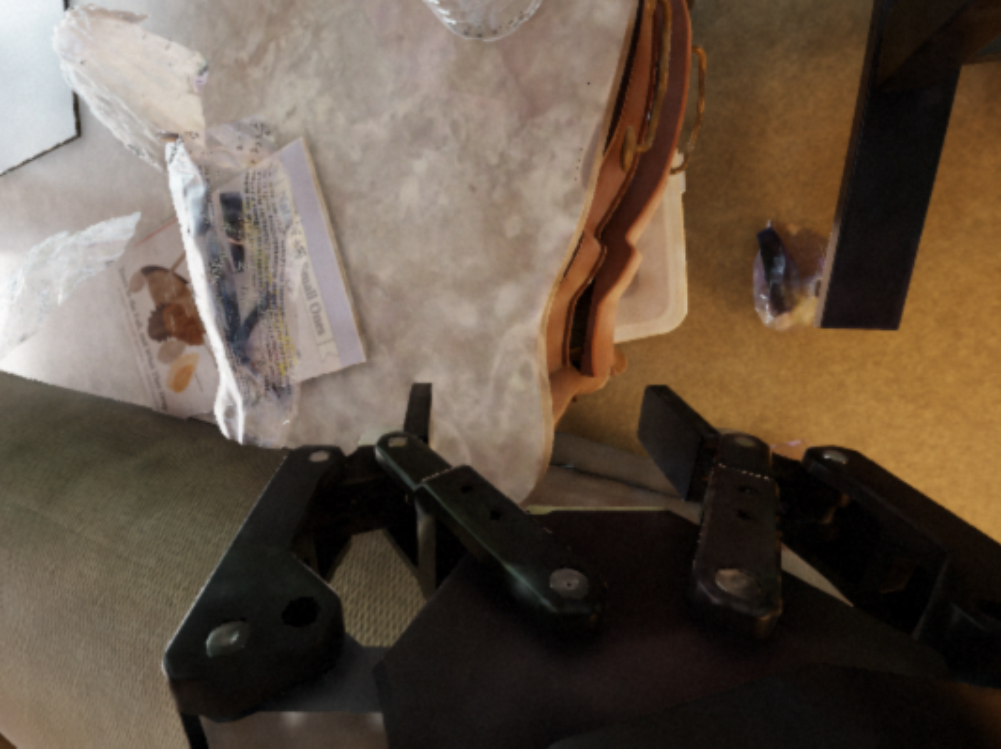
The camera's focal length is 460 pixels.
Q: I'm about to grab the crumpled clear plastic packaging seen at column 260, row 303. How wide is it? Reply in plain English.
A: A gripper closing on the crumpled clear plastic packaging seen at column 260, row 303 needs an opening of about 3.1 inches.
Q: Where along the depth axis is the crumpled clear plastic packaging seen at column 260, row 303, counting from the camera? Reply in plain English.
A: The crumpled clear plastic packaging seen at column 260, row 303 appears at a camera distance of 11.5 inches.
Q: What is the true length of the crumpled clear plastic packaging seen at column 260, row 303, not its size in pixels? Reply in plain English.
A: The actual length of the crumpled clear plastic packaging seen at column 260, row 303 is close to 8.4 inches.
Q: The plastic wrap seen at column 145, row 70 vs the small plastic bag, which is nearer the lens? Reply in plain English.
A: Between the plastic wrap seen at column 145, row 70 and the small plastic bag, the lens is nearest to the plastic wrap.
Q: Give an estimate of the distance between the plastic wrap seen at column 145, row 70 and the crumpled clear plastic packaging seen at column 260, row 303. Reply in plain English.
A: The Euclidean distance from the plastic wrap seen at column 145, row 70 to the crumpled clear plastic packaging seen at column 260, row 303 measures 5.9 inches.
